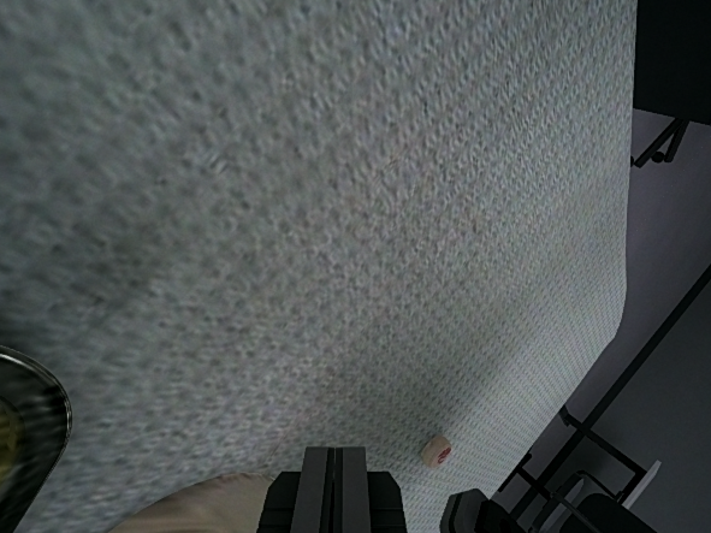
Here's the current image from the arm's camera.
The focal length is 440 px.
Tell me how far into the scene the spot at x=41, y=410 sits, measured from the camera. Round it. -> 11 cm
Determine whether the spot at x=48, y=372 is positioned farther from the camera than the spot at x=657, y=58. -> No
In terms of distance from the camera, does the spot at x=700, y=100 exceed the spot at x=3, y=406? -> Yes
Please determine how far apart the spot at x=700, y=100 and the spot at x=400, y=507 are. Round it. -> 45 cm
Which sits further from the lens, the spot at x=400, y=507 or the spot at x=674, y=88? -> The spot at x=674, y=88
